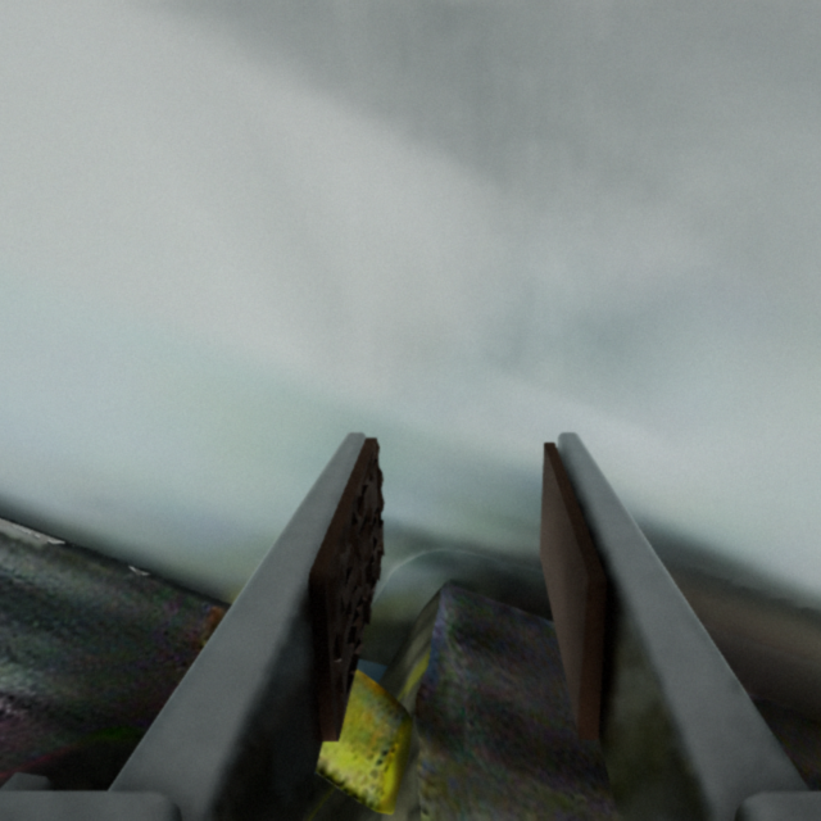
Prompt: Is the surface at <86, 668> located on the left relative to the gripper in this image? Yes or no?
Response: Yes.

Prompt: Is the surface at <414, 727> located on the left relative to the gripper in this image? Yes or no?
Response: Yes.

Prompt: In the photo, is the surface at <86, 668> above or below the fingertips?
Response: Below.

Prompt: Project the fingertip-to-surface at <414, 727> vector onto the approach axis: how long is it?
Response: 0.3 inches.

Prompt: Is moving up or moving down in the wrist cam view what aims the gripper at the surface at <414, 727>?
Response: Down.

